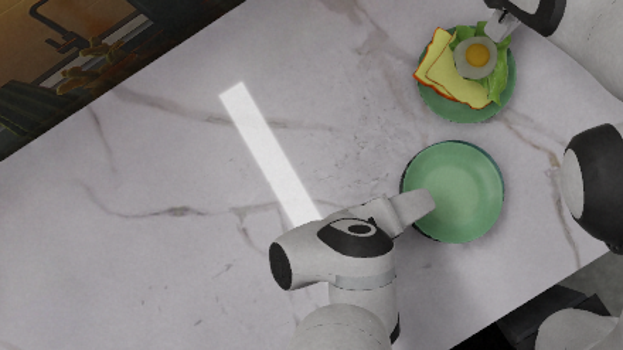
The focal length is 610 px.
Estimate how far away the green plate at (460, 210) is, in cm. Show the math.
Actual size: about 17.8 cm
Edge pixels: (437, 144), (472, 240)
Apparent size = sqrt((472 - 437)^2 + (240 - 144)^2) = 102 px
Distance = focal length * actual size / apparent size = 610 * 17.8 / 102 = 106.5 cm
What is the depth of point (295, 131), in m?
1.141
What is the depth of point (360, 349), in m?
0.550
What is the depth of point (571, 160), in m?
0.559
